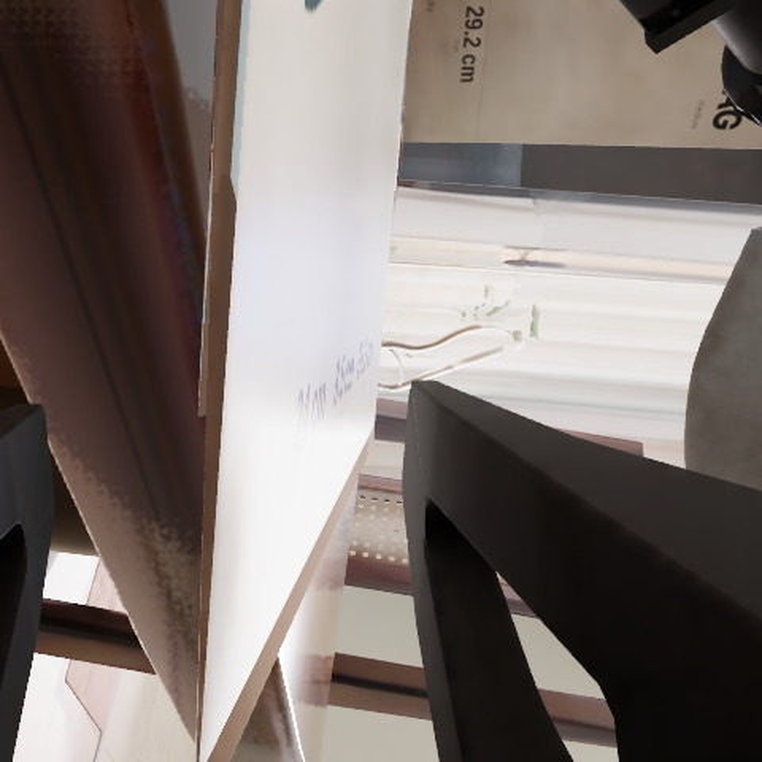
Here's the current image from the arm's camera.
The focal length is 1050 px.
| required lateral move for pixel [64, 486] | Left |
| the flat white paper bag at pixel [294, 172] sideways distance from gripper | Right by 0.3 inches |
| fingertips to the flat white paper bag at pixel [294, 172] along approach axis | 1.0 inches |
| tool tip to pixel [64, 486] along axis | 7.0 inches |
| Vertical gripper aim correction toward the flat white paper bag at pixel [294, 172] (wrist cam) | Up |
